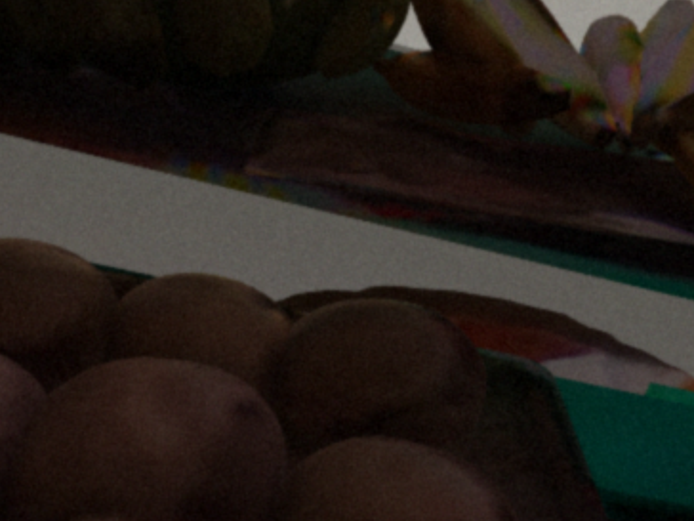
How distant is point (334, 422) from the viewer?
27.9 centimetres

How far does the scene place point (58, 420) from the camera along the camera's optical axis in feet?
0.711

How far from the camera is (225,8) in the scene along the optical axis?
0.275m

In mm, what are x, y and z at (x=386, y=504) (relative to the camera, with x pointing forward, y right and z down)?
(218, 10, 64)

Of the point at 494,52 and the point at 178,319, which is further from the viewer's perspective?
the point at 494,52

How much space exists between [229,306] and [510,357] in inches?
5.56

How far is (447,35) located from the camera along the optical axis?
0.346 meters

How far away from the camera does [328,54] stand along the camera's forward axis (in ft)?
1.086

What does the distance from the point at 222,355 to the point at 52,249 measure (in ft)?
0.247

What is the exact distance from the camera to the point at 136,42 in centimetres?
28.1

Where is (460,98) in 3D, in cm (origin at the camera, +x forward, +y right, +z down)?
(34.4, 4.7, -6.7)

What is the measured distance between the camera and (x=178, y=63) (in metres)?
0.339

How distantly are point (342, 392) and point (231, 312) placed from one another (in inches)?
2.04

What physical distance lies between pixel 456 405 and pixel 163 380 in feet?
0.338

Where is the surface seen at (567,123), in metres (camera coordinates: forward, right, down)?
(0.390, 0.104, -0.064)

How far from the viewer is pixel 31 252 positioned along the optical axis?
0.291 metres

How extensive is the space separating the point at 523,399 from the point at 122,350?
0.175 metres

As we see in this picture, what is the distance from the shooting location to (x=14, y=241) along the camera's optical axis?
29.8 centimetres

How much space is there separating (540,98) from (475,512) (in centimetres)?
18.1
